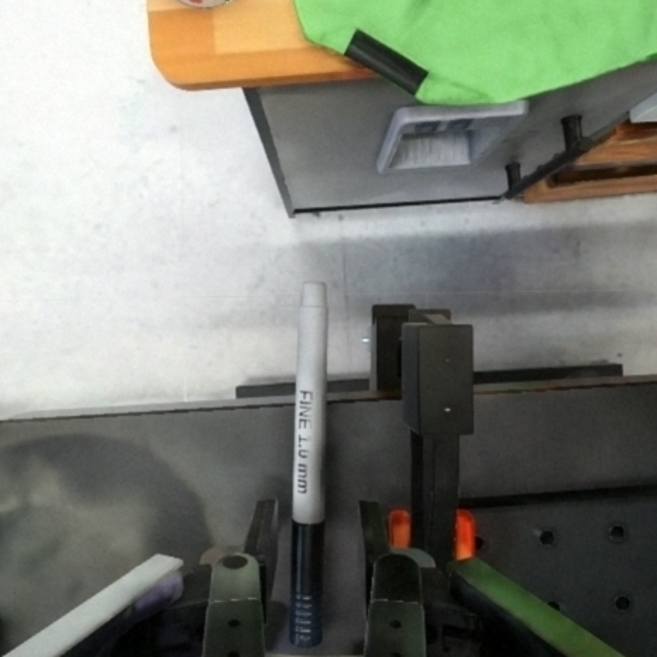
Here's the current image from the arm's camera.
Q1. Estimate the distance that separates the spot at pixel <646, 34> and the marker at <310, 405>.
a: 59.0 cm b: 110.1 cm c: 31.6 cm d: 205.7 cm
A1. c

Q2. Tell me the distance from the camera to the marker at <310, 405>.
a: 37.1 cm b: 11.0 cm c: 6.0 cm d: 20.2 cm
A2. d

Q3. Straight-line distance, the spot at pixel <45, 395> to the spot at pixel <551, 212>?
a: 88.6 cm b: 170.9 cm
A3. a

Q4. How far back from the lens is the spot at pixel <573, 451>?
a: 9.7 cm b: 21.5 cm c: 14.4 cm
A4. b

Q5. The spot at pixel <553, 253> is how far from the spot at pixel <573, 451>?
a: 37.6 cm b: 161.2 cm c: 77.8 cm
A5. c

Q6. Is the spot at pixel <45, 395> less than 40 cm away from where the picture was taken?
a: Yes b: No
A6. b

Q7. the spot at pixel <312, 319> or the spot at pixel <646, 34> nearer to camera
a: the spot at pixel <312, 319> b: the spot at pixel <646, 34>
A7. a

